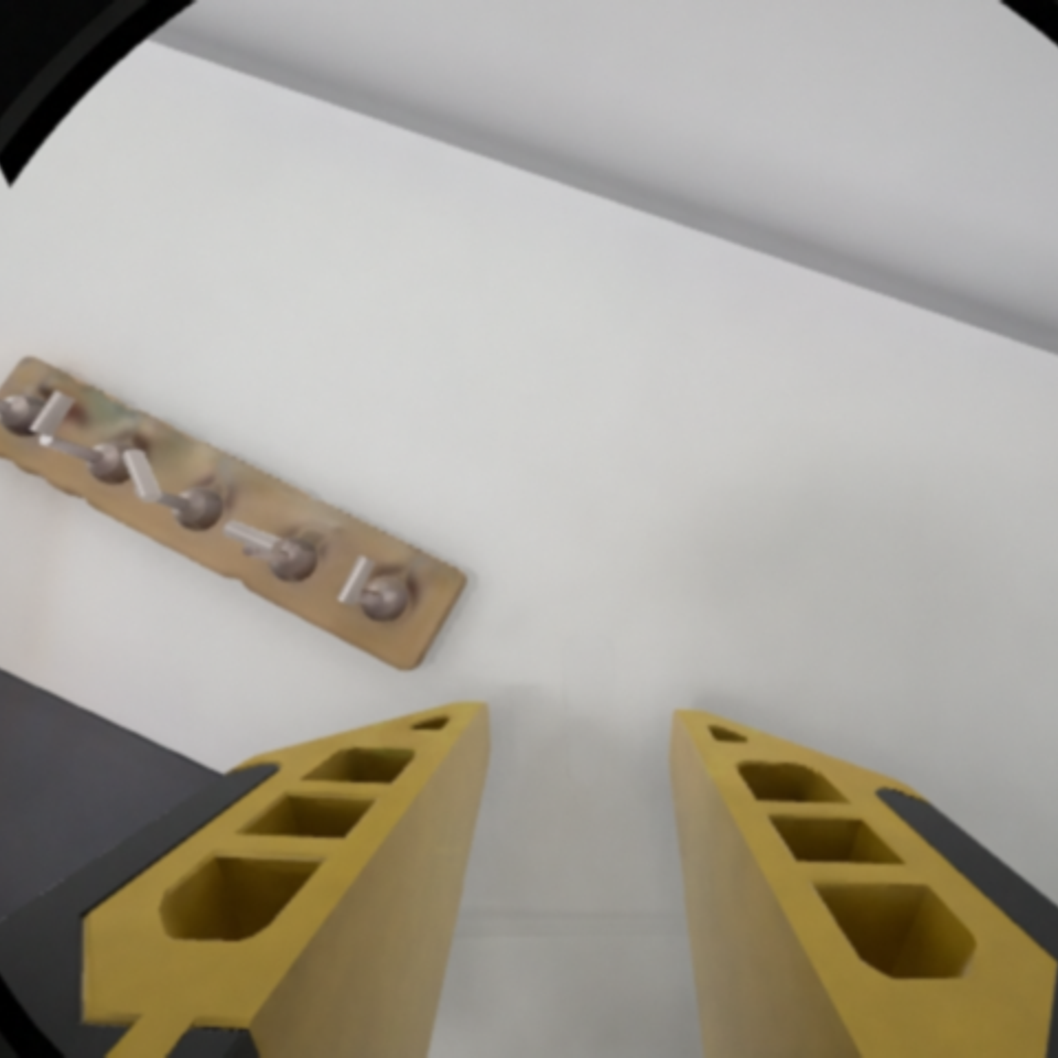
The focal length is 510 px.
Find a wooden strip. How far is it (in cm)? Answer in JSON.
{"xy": [314, 549], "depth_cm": 10.8}
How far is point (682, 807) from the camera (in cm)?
8.5
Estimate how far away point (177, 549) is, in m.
0.109
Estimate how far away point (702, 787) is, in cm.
7.1
